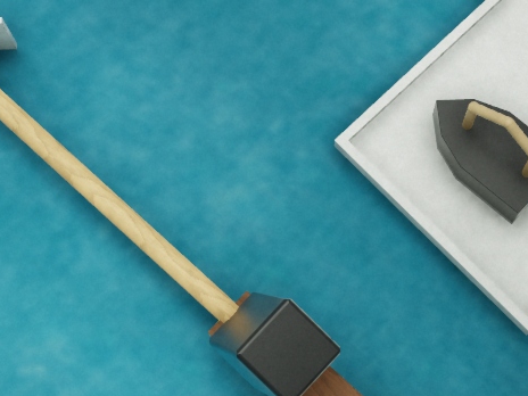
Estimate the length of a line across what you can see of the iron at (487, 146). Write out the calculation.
Physical size ~ 3.4 cm
Edges: (459, 182), (514, 115)
Size in pixels = sqrt((514 - 459)**2 + (182 - 115)**2) = 87 px
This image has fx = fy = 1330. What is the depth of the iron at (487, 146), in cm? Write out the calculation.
Depth = focal length * physical size / size in pixels = 1330 * 3.4 / 87 = 52.0 cm
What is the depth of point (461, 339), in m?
0.531
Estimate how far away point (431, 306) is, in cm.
53.4
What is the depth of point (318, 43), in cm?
56.1
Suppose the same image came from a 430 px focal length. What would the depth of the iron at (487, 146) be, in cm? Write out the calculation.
Depth = focal length * physical size / size in pixels = 430 * 3.4 / 87 = 16.8 cm
